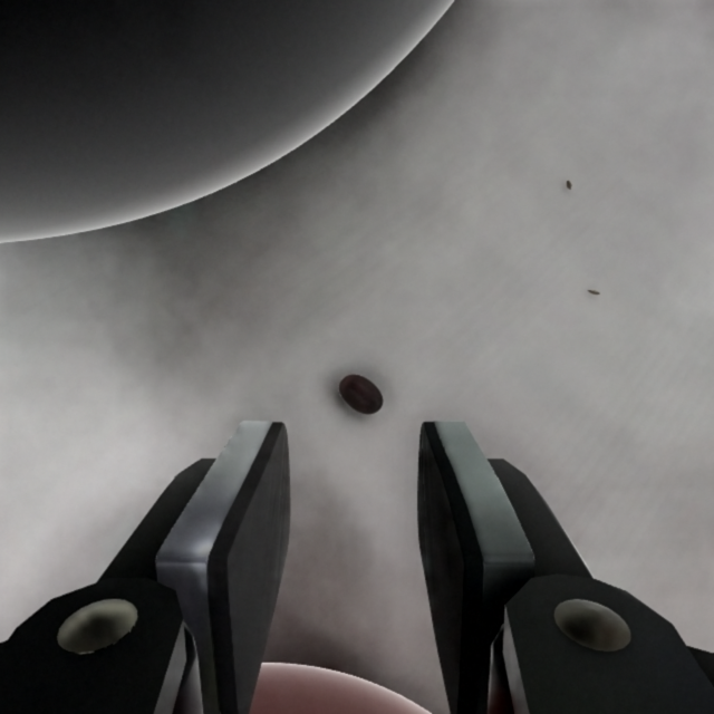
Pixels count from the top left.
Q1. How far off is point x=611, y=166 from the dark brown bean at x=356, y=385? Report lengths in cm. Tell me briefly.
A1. Just about 7.6 cm.

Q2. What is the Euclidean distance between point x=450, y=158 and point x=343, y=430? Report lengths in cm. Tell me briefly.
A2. Around 6.8 cm.

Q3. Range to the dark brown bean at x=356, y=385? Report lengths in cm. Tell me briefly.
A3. That's 11.8 cm.

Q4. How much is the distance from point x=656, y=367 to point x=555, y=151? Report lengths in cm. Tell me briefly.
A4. About 5.6 cm, straight-line.

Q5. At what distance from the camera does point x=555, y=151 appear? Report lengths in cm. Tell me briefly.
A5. About 11.5 cm.

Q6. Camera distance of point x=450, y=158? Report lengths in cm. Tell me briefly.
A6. Close to 11.6 cm.

